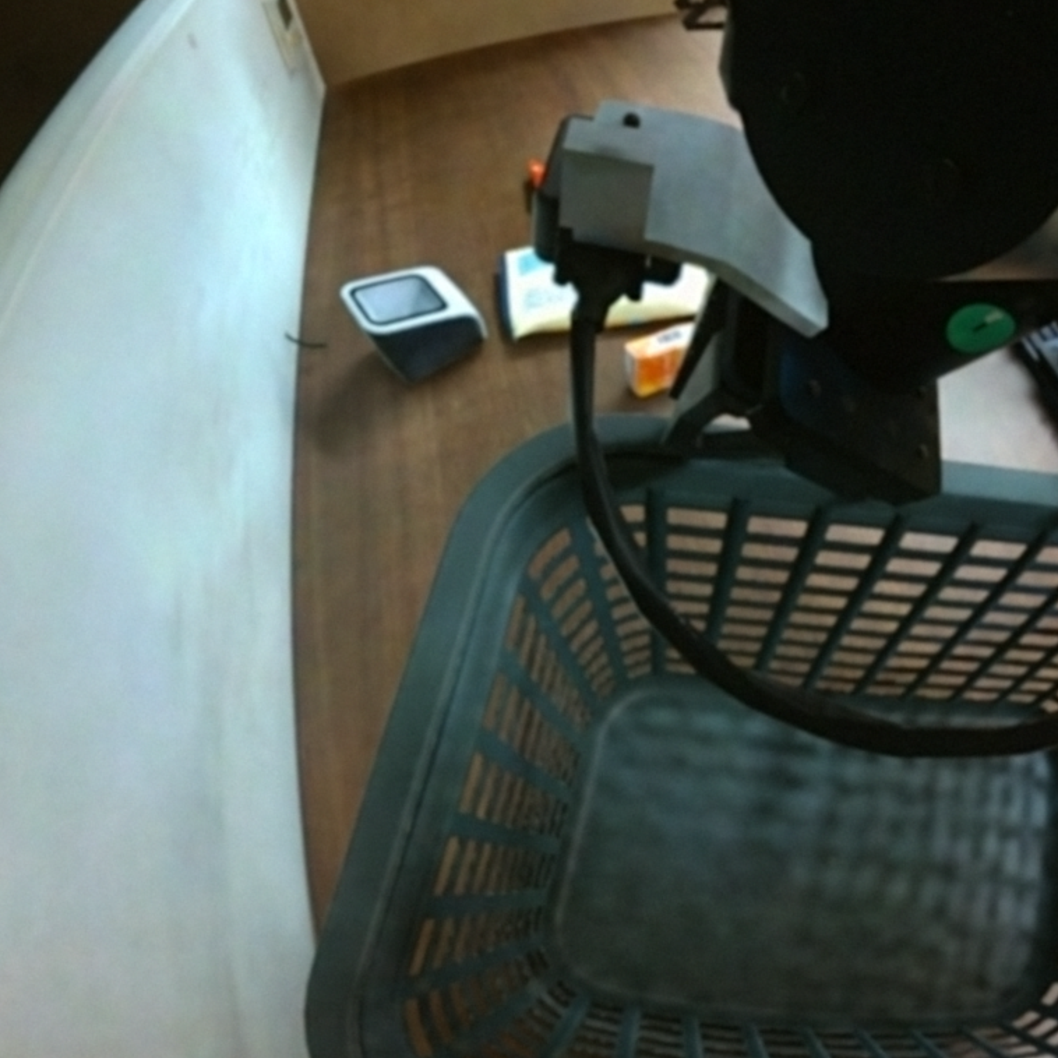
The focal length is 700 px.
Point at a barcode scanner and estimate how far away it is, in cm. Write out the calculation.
Pixel: (412, 309)
Edge pixels: (388, 275), (447, 362)
Apparent size = √((447 − 388)² + (362 − 275)²) = 105 px
Actual size ≈ 10.6 cm
Depth = focal length × actual size / apparent size = 700 × 10.6 / 105 = 70.7 cm
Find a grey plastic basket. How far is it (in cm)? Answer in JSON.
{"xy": [842, 880], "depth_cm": 35.6}
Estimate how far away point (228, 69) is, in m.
0.663
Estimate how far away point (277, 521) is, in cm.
58.9
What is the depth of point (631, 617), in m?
0.384
